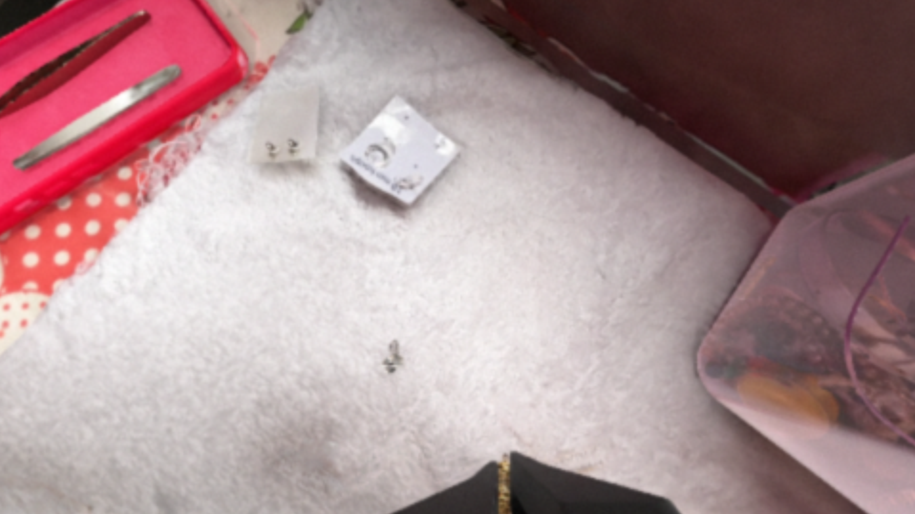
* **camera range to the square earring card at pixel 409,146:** 0.168 m
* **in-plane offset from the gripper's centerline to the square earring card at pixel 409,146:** 0.042 m left, then 0.129 m up
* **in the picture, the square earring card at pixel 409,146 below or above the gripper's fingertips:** Above
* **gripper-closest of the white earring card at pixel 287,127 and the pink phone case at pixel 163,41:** The white earring card
